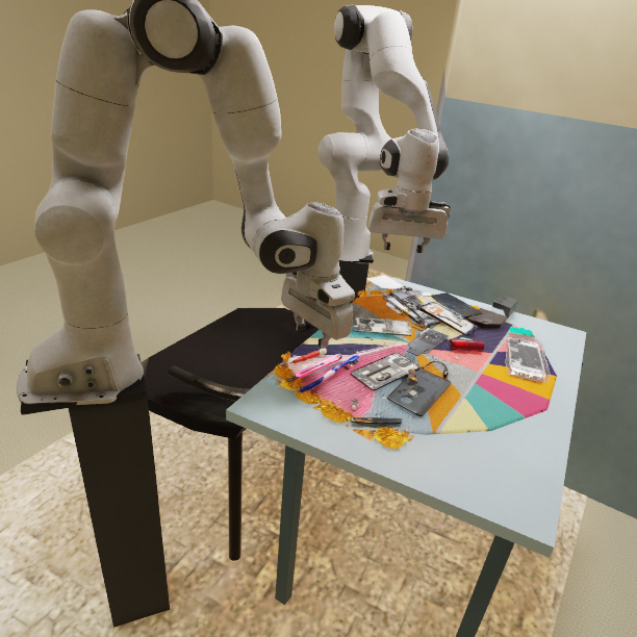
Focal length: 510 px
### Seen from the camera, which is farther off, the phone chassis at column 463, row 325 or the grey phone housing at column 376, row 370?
The phone chassis.

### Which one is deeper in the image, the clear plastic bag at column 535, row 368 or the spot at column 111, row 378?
The clear plastic bag at column 535, row 368.

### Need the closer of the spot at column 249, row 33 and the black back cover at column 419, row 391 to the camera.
The spot at column 249, row 33.

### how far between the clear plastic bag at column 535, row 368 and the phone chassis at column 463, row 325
241 mm.

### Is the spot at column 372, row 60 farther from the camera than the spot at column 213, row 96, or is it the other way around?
The spot at column 372, row 60.

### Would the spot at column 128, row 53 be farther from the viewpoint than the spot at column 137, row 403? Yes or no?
No.

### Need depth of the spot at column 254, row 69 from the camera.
812 mm.

